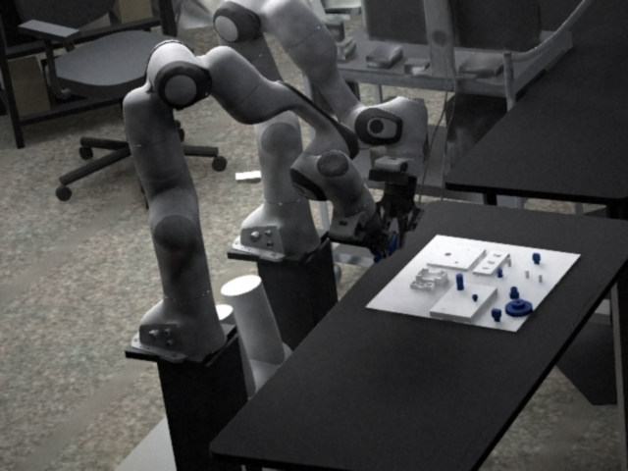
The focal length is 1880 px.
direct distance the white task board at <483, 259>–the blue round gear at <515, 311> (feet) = 0.9
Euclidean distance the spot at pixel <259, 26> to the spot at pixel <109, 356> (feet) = 6.1
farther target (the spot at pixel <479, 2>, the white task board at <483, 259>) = spot at pixel <479, 2>
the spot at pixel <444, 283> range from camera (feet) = 14.6
